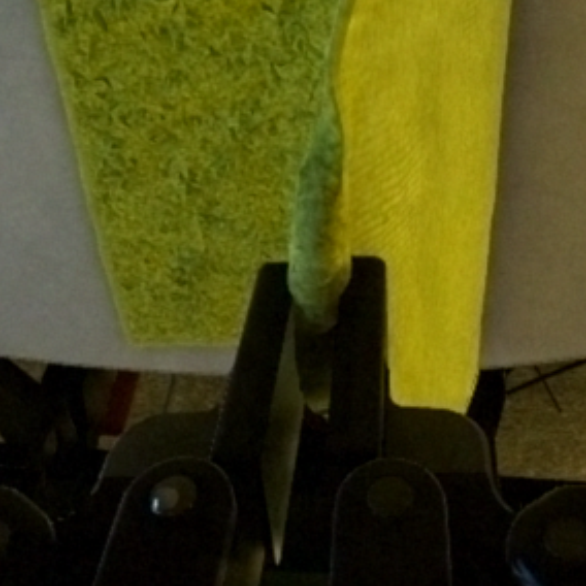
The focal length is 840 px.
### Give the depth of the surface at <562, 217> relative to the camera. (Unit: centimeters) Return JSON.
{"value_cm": 32.5}

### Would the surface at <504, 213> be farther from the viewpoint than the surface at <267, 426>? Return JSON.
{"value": true}

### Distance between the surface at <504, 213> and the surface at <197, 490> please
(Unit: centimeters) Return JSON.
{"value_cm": 25.7}

